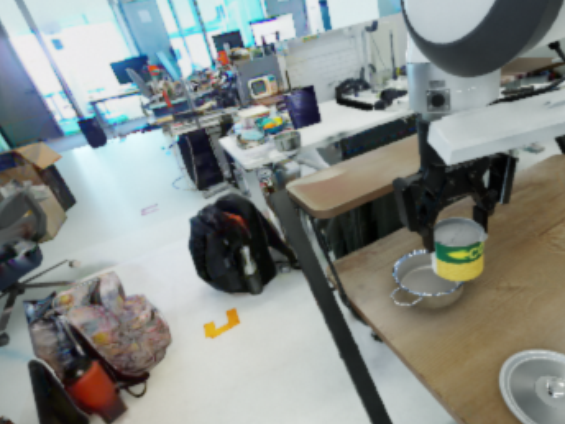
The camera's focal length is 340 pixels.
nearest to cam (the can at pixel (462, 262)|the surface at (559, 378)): the surface at (559, 378)
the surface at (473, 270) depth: 39 centimetres
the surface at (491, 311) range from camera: 40 centimetres
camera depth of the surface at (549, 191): 59 centimetres
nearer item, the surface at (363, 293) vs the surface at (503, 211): the surface at (363, 293)
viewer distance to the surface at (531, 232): 50 centimetres
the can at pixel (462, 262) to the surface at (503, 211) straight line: 27 centimetres
